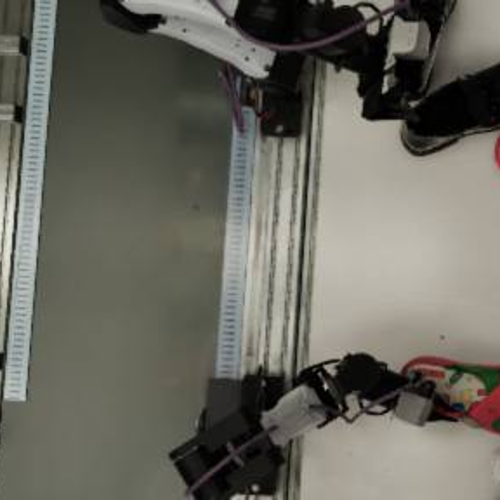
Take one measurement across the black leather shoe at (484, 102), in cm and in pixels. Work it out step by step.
Actual size ≈ 10.4 cm
Edges: (473, 73), (495, 129)
Size in pixels = √((495 − 473)² + (129 − 73)²) = 60 px
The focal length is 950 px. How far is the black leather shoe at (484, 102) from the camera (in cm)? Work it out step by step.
Depth = focal length × actual size ÷ size in pixels = 950 × 10.4 ÷ 60 = 164.7 cm
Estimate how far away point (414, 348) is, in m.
1.64
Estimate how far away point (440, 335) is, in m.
1.64
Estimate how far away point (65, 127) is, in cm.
169.6
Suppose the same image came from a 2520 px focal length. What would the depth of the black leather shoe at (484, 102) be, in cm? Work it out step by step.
Depth = focal length × actual size ÷ size in pixels = 2520 × 10.4 ÷ 60 = 436.8 cm
